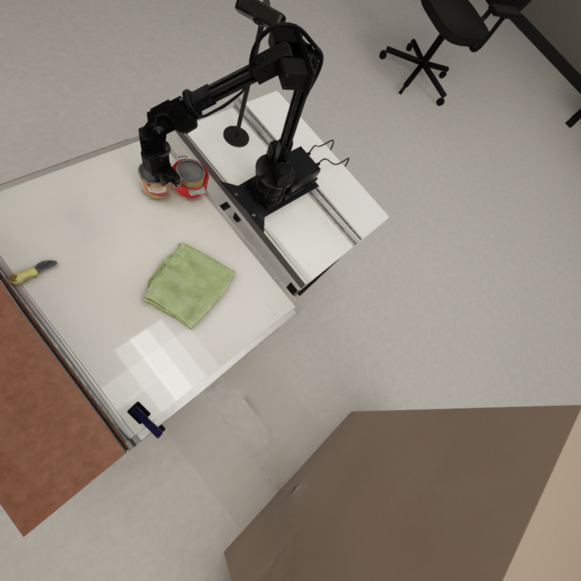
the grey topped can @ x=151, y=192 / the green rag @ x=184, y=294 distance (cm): 25.8
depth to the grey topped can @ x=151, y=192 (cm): 77.1
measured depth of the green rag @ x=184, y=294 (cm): 72.7
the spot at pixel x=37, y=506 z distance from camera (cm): 47.7
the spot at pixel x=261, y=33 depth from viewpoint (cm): 49.0
